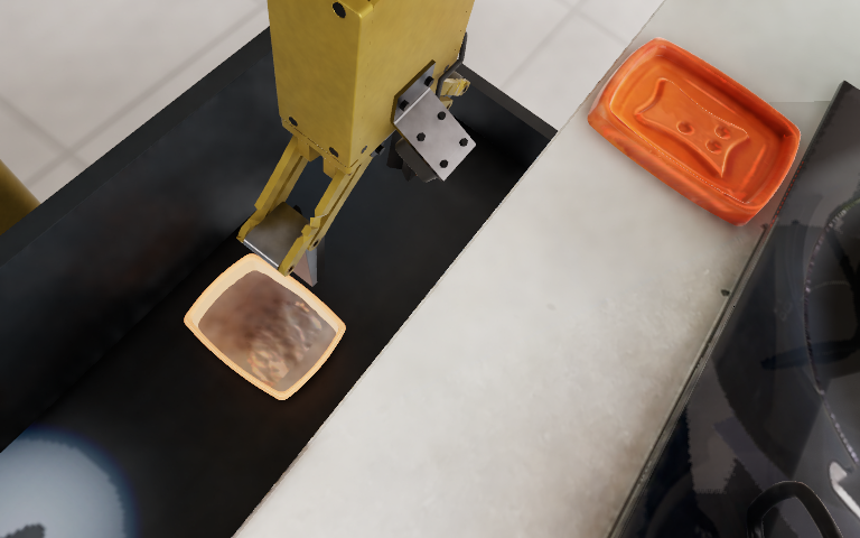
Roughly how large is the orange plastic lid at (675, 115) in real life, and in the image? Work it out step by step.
Actual span ~ 10.8 cm
Opposite edges: (613, 74), (779, 184)
Span in the image = sqrt((779 - 613)**2 + (184 - 74)**2) = 199 px
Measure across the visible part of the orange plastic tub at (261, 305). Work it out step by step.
Actual span ~ 10.7 cm
Opposite edges: (212, 281), (317, 369)
Span in the image = sqrt((317 - 212)**2 + (369 - 281)**2) = 137 px
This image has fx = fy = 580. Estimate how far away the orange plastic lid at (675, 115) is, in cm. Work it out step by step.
Depth = focal length * actual span / span in the image = 580 * 10.8 / 199 = 31.5 cm
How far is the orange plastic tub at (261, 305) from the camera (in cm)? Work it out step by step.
Depth = focal length * actual span / span in the image = 580 * 10.7 / 137 = 45.3 cm
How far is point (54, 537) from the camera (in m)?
0.398
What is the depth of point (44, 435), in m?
0.420
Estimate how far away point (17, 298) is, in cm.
32.5
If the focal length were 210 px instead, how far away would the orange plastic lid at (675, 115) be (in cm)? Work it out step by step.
Depth = focal length * actual span / span in the image = 210 * 10.8 / 199 = 11.4 cm
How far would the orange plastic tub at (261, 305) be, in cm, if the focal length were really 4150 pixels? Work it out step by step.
Depth = focal length * actual span / span in the image = 4150 * 10.7 / 137 = 324.1 cm
